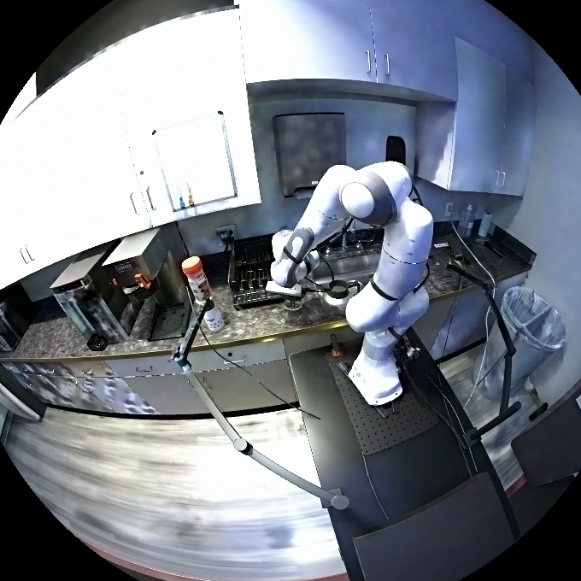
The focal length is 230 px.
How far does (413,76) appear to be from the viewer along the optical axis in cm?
57.0

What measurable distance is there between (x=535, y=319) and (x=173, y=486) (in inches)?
101.71

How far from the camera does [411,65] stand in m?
0.54

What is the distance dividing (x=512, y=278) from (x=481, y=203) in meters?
0.71

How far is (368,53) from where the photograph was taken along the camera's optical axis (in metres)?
0.50

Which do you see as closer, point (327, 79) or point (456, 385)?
point (327, 79)

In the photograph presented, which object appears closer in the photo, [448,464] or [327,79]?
[448,464]

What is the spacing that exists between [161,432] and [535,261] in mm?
3117

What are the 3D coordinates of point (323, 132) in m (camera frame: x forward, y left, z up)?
(0.838, -0.137, 0.680)

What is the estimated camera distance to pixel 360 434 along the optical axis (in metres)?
0.66

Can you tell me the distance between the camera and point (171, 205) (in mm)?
821

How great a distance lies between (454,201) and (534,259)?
0.81 metres

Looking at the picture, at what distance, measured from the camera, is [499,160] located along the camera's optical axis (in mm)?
830

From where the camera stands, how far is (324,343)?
3.512 feet

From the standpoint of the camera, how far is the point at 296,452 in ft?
4.12

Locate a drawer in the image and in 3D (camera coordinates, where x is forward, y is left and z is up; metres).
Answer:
(128, 365), at (0.985, 0.857, -0.400)

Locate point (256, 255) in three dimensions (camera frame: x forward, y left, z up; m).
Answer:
(1.320, 0.195, 0.198)

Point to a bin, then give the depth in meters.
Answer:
(547, 327), 0.919 meters

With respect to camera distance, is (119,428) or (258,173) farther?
(119,428)
